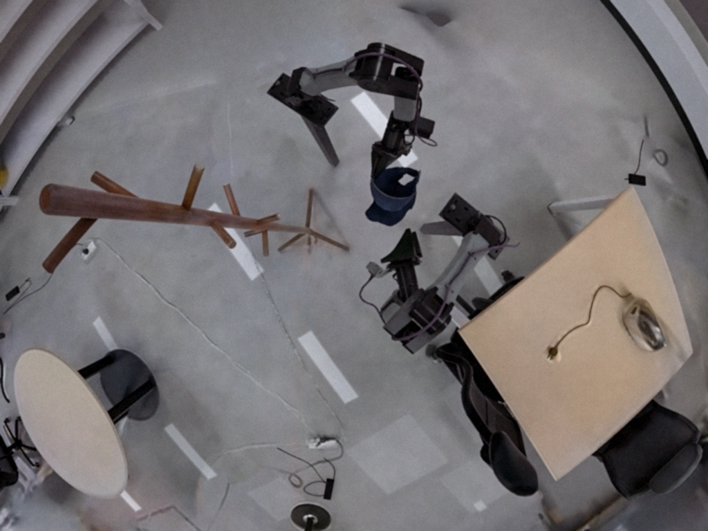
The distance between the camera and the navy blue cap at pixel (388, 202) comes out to 0.9m.
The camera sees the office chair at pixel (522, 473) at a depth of 0.8m.
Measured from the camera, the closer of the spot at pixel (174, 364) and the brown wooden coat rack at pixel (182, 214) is the brown wooden coat rack at pixel (182, 214).
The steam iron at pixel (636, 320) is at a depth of 1.1m.
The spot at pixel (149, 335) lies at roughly 2.1m from the camera.
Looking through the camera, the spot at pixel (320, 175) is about 1.9m away.
